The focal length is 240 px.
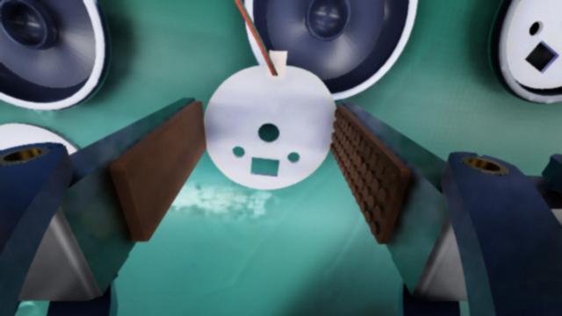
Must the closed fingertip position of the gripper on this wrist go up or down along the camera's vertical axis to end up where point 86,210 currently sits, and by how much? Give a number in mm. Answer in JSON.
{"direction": "down", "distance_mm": 23}

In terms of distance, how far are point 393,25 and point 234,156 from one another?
87 mm

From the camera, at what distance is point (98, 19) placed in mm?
89

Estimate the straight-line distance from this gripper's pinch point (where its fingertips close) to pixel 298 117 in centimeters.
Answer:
1.3

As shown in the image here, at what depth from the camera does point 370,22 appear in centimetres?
10.1

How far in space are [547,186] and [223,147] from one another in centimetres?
9.2

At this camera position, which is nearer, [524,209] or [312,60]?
[524,209]

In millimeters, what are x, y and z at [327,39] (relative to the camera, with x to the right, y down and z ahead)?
(19, -49, 99)

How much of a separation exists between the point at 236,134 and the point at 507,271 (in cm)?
8.8

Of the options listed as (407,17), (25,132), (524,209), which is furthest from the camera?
(25,132)

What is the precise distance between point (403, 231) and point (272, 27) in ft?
0.30

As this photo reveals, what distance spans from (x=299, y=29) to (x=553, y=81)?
11.7 centimetres

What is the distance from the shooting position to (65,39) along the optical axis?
10.0 centimetres

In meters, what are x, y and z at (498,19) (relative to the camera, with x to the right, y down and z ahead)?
(0.087, -0.055, 0.095)

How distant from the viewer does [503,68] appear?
101 millimetres

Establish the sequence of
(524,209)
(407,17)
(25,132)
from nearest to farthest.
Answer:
(524,209) < (407,17) < (25,132)

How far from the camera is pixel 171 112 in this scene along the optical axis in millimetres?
73

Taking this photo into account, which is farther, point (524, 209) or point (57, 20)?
point (57, 20)

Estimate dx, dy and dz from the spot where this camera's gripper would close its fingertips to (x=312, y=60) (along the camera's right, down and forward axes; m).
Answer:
(0.019, -0.030, 0.006)

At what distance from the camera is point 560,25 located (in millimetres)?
97

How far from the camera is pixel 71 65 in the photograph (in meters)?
0.10

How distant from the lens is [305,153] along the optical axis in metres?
0.10

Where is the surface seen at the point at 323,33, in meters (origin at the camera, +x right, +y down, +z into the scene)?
(0.018, -0.054, 0.102)

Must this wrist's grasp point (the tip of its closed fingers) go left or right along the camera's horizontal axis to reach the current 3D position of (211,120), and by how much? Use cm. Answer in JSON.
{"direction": "left", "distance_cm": 2.3}

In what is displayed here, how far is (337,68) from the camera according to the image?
10.8 centimetres

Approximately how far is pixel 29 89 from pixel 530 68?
0.22 meters
